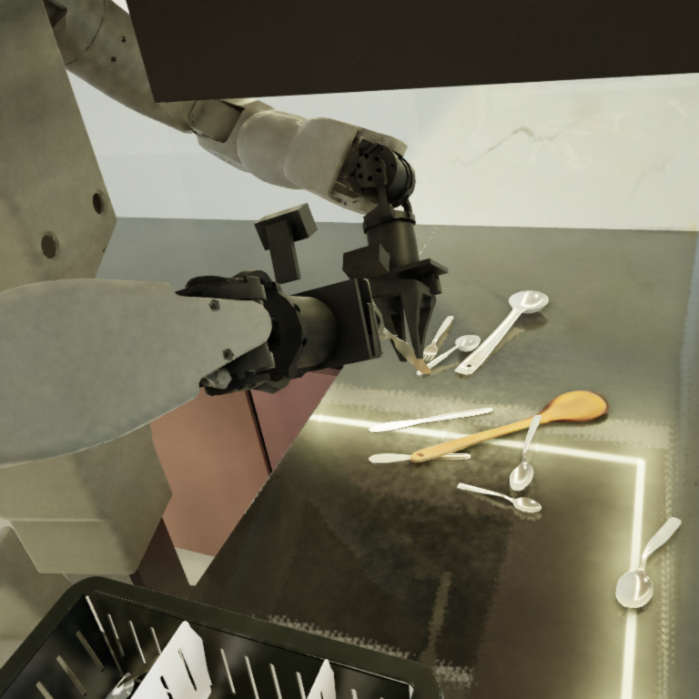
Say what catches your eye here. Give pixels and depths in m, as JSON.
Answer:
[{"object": "small silver teaspoon", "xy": [525, 501], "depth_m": 0.875}, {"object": "wooden utensil", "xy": [583, 403], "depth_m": 1.014}, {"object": "silver ladle", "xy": [527, 306], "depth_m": 1.276}, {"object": "silver tablespoon", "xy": [627, 592], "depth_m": 0.746}, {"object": "silver table knife", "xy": [462, 414], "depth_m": 1.039}]

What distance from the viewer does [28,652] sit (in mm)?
475

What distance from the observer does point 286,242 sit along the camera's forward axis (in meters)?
0.551

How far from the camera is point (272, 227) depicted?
556 millimetres

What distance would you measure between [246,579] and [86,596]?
0.331 meters

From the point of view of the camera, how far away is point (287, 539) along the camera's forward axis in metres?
0.884

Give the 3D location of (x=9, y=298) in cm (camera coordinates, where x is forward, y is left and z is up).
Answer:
(34.7, 17.2, 2.5)

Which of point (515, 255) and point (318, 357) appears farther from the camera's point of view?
point (515, 255)

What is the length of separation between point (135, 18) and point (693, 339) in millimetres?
1042

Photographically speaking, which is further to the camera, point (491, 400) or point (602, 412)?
point (491, 400)

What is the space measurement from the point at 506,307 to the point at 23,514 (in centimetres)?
87.2

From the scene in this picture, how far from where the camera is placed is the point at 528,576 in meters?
0.785

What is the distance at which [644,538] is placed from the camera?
0.806 m

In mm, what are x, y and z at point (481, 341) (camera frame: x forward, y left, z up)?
(1204, -232, 14)

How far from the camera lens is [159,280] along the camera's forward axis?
1.613 metres

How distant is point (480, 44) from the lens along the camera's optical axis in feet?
0.915

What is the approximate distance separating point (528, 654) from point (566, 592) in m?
0.091

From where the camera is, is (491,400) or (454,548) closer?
(454,548)
